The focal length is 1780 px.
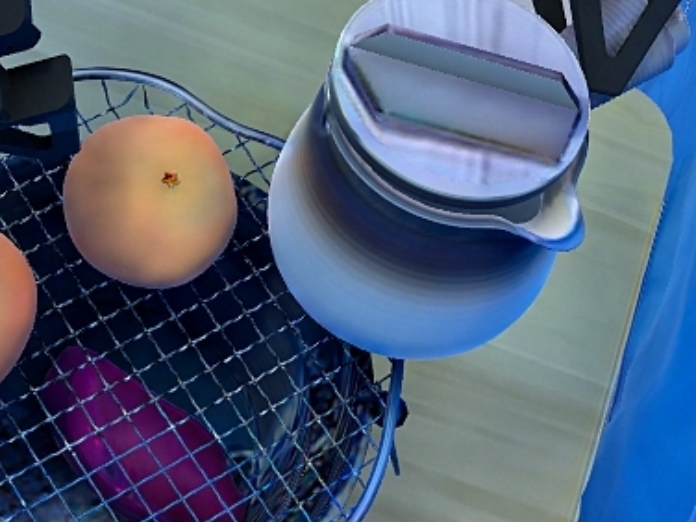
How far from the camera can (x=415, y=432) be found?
0.968 meters

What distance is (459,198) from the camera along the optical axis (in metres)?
0.636

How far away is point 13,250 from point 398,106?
18.7 centimetres

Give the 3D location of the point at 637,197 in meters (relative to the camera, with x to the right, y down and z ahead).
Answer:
(0.171, -0.038, 1.050)

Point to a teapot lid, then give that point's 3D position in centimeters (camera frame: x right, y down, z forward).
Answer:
[419, 69], at (2.6, -7.1, 65.9)

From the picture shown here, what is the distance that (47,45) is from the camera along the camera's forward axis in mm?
1021

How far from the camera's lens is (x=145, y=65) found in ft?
3.370

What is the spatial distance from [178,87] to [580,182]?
314 millimetres

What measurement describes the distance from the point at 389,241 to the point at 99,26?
0.427 m

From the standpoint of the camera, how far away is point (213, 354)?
2.942ft

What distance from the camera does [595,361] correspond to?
1003 mm

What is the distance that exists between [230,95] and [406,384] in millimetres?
197

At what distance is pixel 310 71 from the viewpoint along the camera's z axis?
1045 millimetres

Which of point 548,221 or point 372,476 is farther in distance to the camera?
point 372,476

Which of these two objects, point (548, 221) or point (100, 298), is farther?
point (100, 298)

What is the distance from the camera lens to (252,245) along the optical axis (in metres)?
0.855

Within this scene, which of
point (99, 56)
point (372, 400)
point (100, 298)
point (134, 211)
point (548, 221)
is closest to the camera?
point (548, 221)

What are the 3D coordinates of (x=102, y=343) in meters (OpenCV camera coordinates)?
(-0.122, 0.041, 0.890)

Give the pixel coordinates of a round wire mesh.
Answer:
(380,471)
